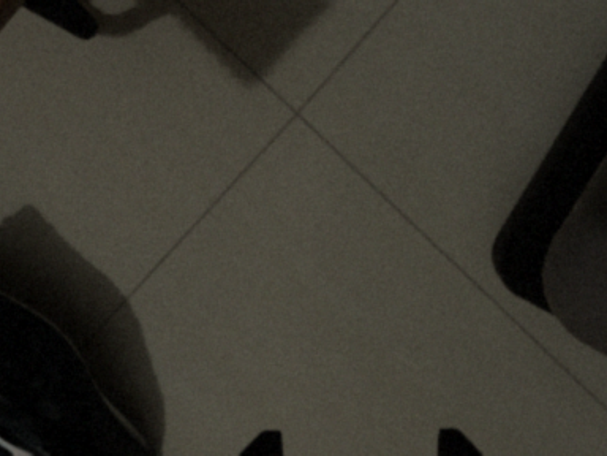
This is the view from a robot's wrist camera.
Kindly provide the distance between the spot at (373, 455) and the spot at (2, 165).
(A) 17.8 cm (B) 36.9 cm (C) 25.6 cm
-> B
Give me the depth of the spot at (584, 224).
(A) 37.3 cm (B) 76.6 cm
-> A
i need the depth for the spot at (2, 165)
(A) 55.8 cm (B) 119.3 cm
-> A
